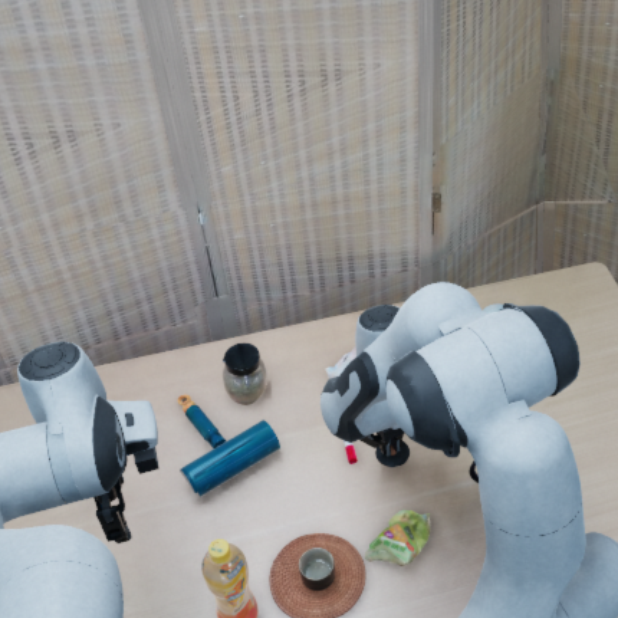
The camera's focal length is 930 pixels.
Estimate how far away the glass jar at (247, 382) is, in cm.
177.5
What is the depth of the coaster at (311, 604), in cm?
155.7
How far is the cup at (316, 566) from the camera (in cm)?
147.1
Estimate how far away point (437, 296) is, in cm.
107.2
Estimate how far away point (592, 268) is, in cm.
202.0
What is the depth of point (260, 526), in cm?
162.7
